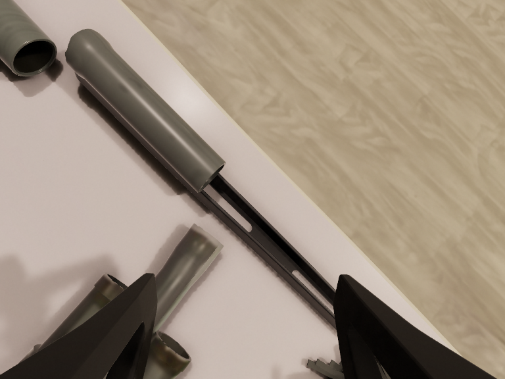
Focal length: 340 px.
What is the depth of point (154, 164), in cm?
24.0
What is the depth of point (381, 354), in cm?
7.8
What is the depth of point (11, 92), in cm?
23.2
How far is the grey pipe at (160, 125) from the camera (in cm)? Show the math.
Real span ≈ 12.1 cm
Endpoints: (71, 36), (213, 178)
Span in pixels = √((213 - 71)² + (178 - 36)²) = 201 px
Distance = focal length × real span / span in pixels = 340 × 12.1 / 201 = 20.5 cm
